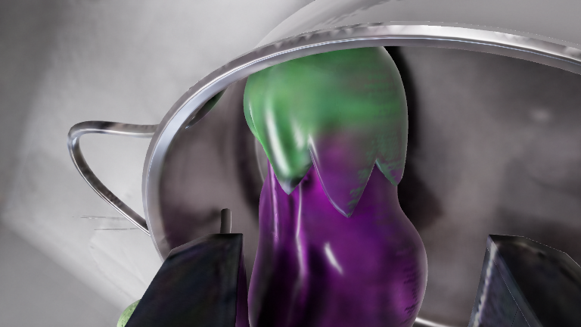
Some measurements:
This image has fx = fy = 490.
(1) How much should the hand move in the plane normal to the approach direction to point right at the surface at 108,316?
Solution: Left: 7.9 cm; down: 7.6 cm.
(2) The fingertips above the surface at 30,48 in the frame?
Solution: Nope.
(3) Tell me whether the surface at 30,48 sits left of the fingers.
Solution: Yep.
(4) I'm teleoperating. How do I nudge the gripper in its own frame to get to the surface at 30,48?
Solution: Left: 6.5 cm; up: 3.3 cm; forward: 3.1 cm.
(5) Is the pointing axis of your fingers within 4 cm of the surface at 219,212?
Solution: Yep.
